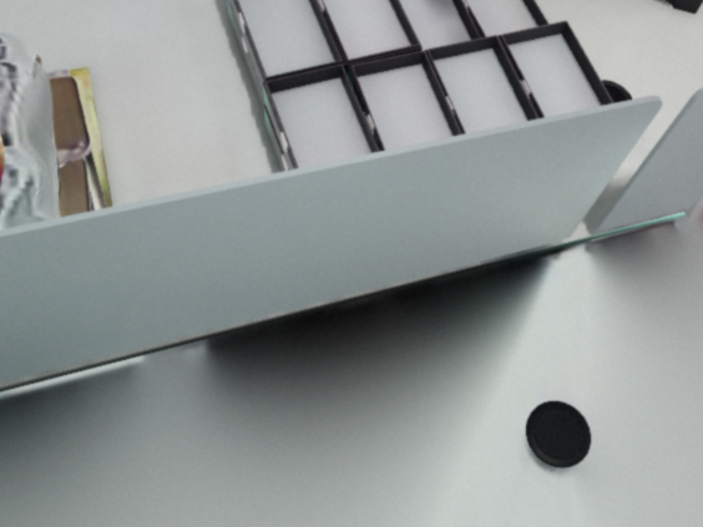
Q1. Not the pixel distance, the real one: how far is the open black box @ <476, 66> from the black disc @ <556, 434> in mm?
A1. 492 mm

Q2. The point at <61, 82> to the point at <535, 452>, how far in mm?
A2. 716 mm

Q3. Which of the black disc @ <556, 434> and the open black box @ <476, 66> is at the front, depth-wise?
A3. the black disc

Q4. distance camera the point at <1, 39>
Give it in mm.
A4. 854 mm

